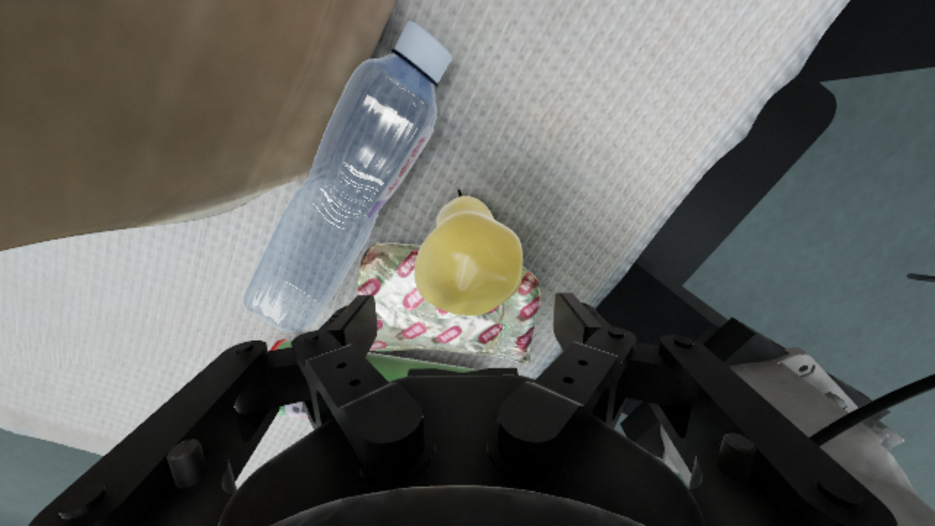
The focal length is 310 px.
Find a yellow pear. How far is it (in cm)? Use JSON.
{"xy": [475, 250], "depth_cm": 18.4}
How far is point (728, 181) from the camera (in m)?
0.81
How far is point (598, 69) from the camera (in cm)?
22.3
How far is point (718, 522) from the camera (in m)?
0.05
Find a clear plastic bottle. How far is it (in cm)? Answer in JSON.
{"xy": [345, 209], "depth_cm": 21.0}
